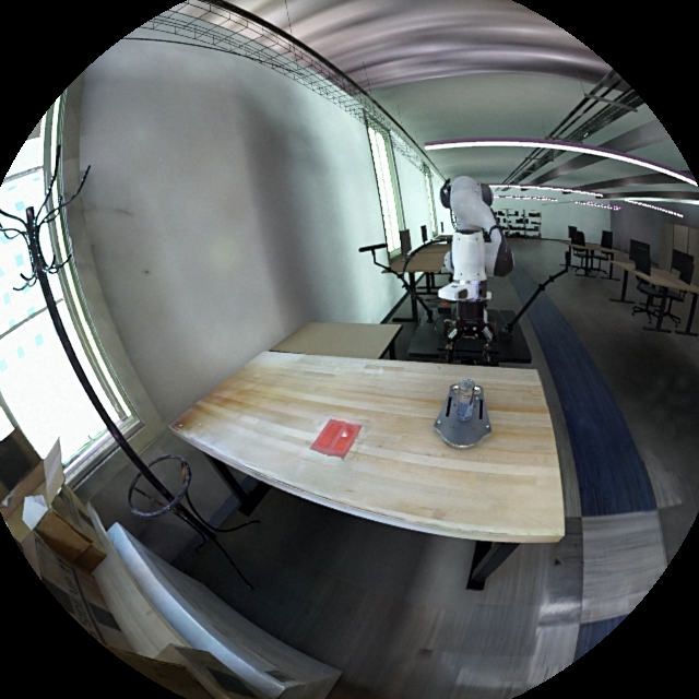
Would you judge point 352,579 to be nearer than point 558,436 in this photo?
Yes

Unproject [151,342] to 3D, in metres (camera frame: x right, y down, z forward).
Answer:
(-0.871, -0.031, 0.942)

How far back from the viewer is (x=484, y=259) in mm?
569

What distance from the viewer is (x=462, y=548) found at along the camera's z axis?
3.122ft

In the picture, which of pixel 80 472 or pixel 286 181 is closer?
pixel 80 472

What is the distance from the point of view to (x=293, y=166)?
164.7cm

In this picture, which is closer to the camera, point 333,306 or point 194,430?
point 194,430

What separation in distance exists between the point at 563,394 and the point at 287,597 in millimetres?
2368

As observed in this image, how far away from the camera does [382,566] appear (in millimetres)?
963

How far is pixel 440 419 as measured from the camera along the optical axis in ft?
2.62

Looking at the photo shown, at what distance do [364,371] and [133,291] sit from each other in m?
1.09

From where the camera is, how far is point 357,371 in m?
1.21

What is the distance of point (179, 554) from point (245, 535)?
0.42 metres

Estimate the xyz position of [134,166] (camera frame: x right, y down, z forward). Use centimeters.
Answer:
(-94.5, -80.5, 69.3)

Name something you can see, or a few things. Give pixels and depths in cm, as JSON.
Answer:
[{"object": "black stand", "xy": [181, 509], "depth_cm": 80.7}, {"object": "soda can", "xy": [466, 391], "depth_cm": 70.3}]

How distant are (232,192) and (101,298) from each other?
922mm

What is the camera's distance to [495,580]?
29.41 inches

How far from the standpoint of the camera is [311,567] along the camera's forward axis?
997mm
